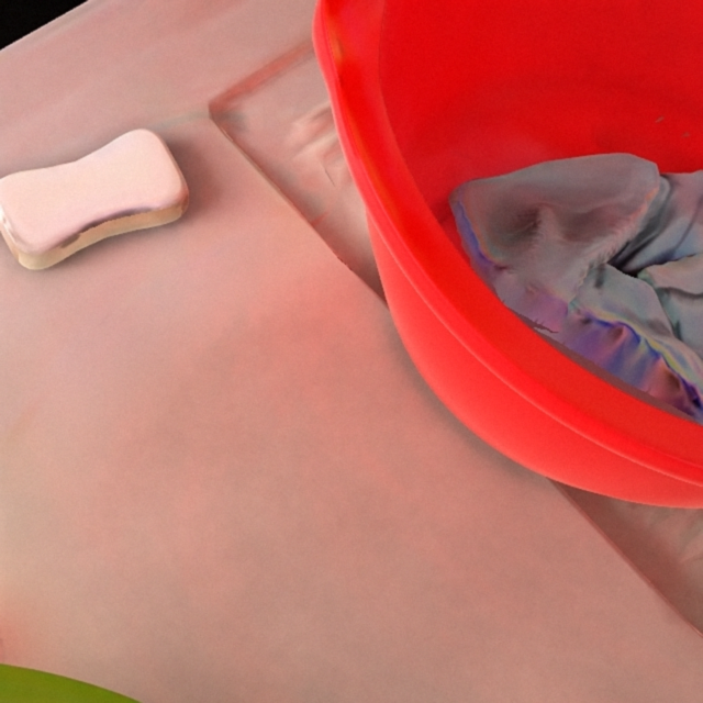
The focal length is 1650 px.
**Report the point-to-point distance between the surface at <540, 171> and the white bar soap at <121, 181>. I need it in inches.**
8.4 in

**What is the depth value of the white bar soap at <121, 181> in inches?**
31.2 in

**how far away is the surface at <572, 183> from the camera in this shot
I need it in inches.**
32.8 in

**Ranking the surface at <11, 18> and the surface at <629, 187> by distance from the camera, which comes out farther?**
the surface at <11, 18>

**From this vantage point, how far off is the surface at <449, 389> in inches?**
28.8 in

